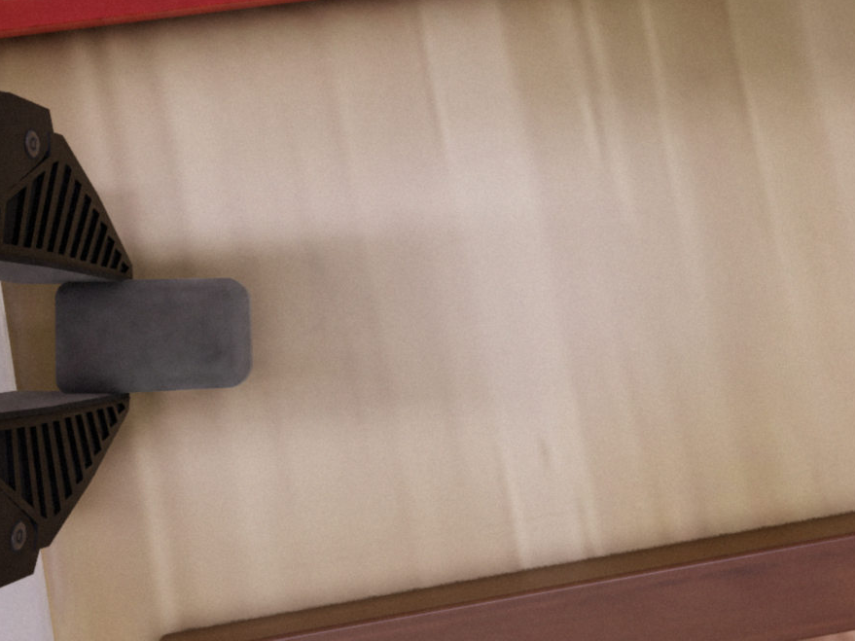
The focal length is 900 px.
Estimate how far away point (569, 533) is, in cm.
25.2
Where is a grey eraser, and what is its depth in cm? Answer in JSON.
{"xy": [154, 338], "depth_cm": 19.9}
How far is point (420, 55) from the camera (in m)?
0.259
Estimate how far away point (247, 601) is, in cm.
24.8
